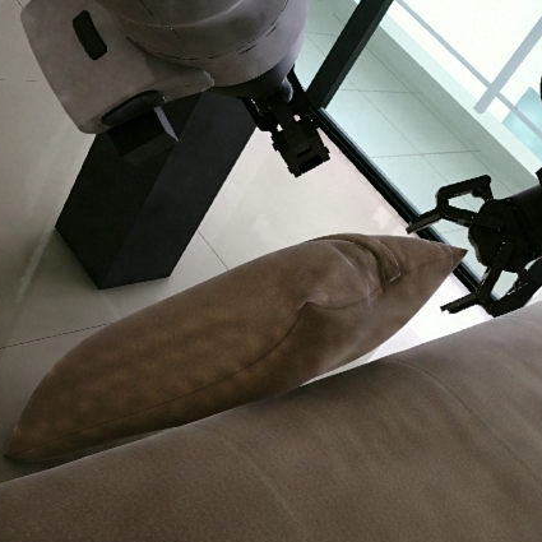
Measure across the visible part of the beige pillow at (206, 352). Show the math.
Physical span ≈ 55.2 cm
Edges: (11, 436), (455, 246)
Apparent span = sqrt((455 - 11)^2 + (436 - 246)^2) = 483 px
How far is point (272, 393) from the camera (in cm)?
77.9
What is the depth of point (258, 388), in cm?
76.3
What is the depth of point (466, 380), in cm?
90.7
